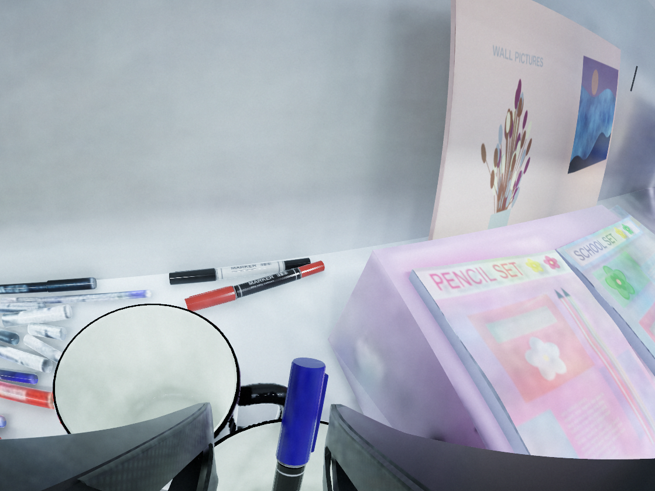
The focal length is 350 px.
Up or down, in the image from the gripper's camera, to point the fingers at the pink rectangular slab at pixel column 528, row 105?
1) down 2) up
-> 2
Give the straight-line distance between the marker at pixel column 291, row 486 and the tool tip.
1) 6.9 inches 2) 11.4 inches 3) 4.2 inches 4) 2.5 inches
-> 4
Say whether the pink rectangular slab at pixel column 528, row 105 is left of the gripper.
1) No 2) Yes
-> 1
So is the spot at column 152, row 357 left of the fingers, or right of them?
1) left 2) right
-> 1
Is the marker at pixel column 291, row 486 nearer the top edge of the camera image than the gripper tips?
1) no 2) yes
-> 1
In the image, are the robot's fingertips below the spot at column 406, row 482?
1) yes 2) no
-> 2
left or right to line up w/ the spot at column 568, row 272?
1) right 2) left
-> 1
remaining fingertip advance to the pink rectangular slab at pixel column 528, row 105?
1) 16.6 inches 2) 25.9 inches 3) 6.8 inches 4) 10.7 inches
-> 3
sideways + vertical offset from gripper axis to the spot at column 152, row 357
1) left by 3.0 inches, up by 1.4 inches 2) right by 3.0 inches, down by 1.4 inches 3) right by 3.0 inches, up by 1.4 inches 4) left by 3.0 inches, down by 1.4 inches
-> 4
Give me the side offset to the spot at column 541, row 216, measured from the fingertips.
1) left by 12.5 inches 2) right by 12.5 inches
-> 2
